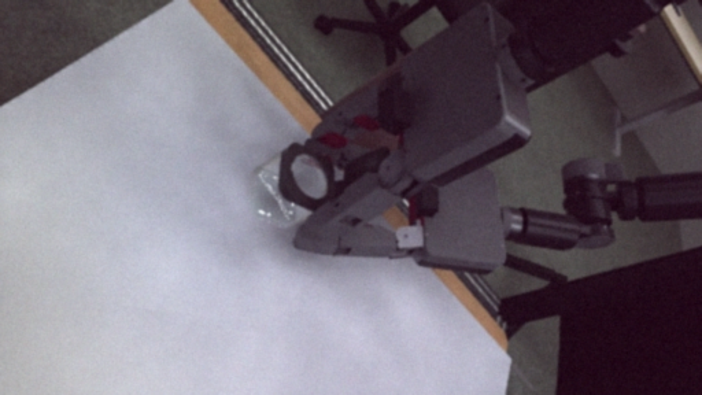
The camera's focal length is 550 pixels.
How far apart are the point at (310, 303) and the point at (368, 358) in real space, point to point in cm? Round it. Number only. 11
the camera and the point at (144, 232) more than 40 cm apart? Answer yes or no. yes
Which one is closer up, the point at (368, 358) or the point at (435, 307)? point at (368, 358)
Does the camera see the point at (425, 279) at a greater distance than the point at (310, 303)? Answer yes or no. yes
